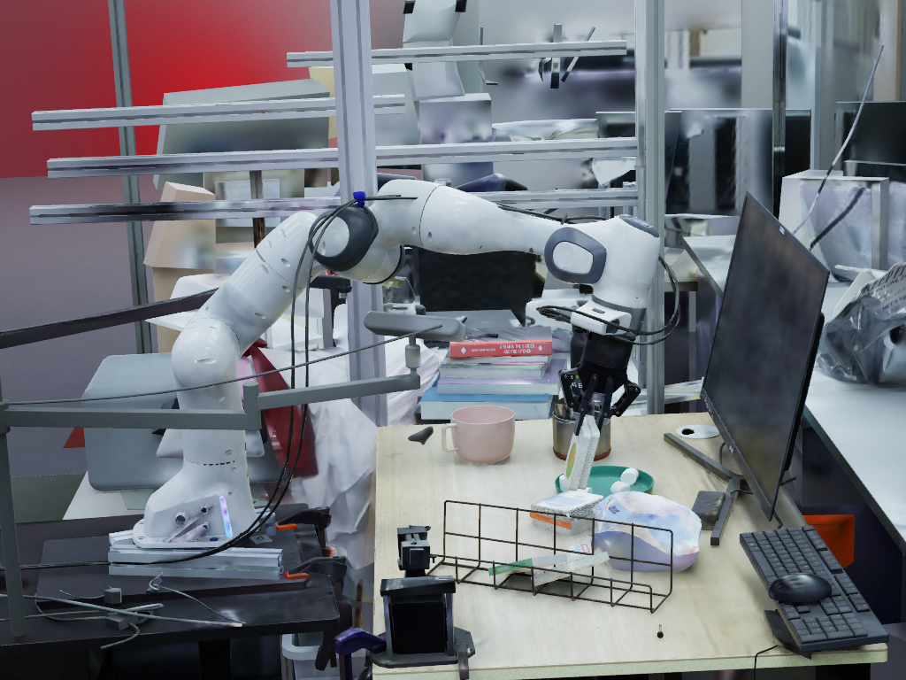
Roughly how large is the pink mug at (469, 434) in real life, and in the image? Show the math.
Actual size ≈ 14.6 cm
Opposite edges: (441, 434), (514, 434)
Size in pixels = 514 − 441 = 73 px
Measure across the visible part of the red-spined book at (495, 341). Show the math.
Actual size ≈ 22.6 cm
Opposite edges: (449, 343), (552, 340)
Size in pixels = √((552 − 449)² + (343 − 340)²) = 103 px
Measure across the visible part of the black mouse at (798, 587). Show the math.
Actual size ≈ 9.1 cm
Opposite edges: (769, 587), (831, 587)
Size in pixels = 831 − 769 = 62 px
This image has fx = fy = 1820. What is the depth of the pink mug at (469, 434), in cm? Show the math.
Depth = focal length × actual size ÷ size in pixels = 1820 × 14.6 ÷ 73 = 364.0 cm
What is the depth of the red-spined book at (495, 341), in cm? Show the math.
Depth = focal length × actual size ÷ size in pixels = 1820 × 22.6 ÷ 103 = 399.3 cm
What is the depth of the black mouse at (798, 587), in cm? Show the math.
Depth = focal length × actual size ÷ size in pixels = 1820 × 9.1 ÷ 62 = 267.1 cm
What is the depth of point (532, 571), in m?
2.90
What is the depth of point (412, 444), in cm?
371.4
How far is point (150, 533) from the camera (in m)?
3.17
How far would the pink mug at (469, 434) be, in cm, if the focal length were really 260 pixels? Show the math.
Depth = focal length × actual size ÷ size in pixels = 260 × 14.6 ÷ 73 = 52.0 cm
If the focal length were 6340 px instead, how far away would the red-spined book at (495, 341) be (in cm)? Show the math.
Depth = focal length × actual size ÷ size in pixels = 6340 × 22.6 ÷ 103 = 1391.1 cm
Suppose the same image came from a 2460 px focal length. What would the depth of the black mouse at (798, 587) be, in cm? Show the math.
Depth = focal length × actual size ÷ size in pixels = 2460 × 9.1 ÷ 62 = 361.1 cm
